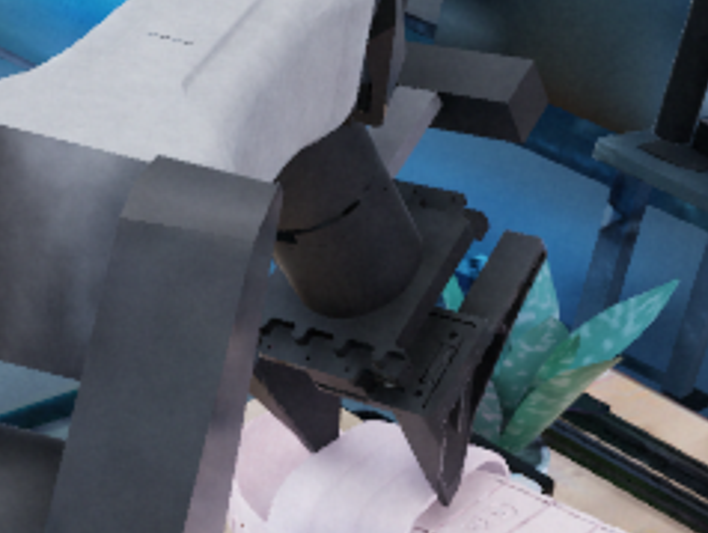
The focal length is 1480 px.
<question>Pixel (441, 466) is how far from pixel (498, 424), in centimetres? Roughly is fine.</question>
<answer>About 45cm</answer>
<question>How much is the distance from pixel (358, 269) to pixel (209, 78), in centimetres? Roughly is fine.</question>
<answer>About 24cm</answer>
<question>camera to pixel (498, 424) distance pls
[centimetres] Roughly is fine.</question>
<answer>About 106cm</answer>
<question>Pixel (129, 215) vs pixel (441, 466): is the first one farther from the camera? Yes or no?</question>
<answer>No</answer>
